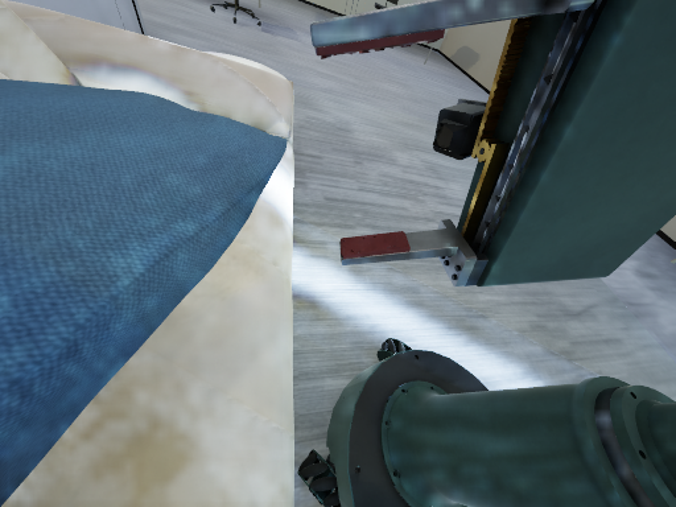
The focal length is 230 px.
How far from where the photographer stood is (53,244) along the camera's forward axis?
80mm

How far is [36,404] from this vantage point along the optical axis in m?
0.08

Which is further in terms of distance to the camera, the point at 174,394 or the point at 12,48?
the point at 12,48

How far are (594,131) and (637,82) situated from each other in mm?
14

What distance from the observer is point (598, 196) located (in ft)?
0.31

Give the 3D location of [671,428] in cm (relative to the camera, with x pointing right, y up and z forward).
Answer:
(29.6, -15.5, 20.1)

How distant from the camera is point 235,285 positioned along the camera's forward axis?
48.5 centimetres

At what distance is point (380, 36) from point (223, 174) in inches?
3.49

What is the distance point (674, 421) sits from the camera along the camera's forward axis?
20.2cm

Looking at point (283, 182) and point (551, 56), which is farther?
point (283, 182)

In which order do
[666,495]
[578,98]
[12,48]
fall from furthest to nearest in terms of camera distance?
[12,48], [666,495], [578,98]

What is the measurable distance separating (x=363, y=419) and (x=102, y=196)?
62.5 cm

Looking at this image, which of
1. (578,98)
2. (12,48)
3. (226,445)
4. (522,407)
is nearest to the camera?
(578,98)

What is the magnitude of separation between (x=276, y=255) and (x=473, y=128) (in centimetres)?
52.1

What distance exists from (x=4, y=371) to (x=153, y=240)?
0.06m

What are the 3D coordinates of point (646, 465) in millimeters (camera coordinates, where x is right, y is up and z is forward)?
(268, -184, 197)

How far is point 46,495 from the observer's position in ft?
0.89

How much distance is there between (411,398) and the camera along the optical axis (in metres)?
0.55

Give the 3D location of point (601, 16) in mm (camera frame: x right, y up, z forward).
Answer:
(74, 67, 64)

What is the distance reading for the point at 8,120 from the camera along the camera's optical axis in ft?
0.29

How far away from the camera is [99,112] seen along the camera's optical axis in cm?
10.3

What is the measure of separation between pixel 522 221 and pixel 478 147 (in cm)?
4.2

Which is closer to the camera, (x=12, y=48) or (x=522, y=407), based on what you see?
(x=522, y=407)
